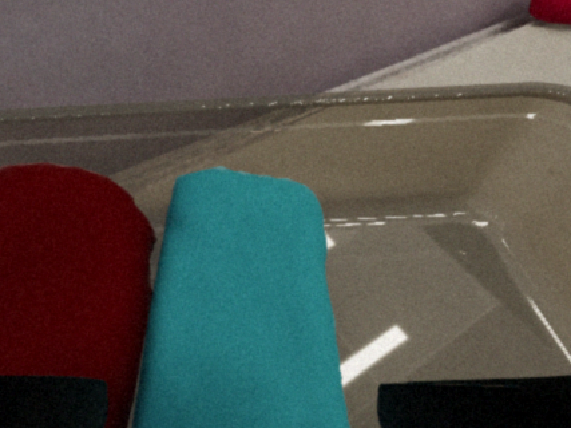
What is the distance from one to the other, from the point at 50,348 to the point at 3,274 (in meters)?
0.04

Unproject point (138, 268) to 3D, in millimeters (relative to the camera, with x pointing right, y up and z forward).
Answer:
(-82, -30, 168)

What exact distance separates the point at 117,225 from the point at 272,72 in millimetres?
269

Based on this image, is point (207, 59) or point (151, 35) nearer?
point (151, 35)

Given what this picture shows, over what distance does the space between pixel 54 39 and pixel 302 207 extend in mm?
211

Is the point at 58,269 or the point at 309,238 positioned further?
the point at 309,238

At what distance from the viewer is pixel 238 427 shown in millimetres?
136

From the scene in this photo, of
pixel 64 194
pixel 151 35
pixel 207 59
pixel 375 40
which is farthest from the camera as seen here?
pixel 375 40

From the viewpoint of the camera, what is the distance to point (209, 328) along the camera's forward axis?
0.523 ft

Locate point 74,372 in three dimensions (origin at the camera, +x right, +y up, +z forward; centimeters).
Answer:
(-9.2, -6.9, 12.5)

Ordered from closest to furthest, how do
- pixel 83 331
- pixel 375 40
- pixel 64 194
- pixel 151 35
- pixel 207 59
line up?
pixel 83 331
pixel 64 194
pixel 151 35
pixel 207 59
pixel 375 40

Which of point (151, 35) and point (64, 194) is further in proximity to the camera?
point (151, 35)

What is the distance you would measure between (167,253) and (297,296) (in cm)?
7.7

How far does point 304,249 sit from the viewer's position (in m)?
0.19

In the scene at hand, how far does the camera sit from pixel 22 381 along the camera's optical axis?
0.05 meters

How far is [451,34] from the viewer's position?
0.55 metres

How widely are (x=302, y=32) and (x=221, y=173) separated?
234 mm

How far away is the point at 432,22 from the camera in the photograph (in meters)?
0.49

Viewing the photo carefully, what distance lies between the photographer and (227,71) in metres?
0.33

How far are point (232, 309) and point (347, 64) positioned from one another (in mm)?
377

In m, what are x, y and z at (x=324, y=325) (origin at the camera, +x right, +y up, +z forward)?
(0.018, -0.058, 0.170)

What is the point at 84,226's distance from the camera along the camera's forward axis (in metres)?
0.16

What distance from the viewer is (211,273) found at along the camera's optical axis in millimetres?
174
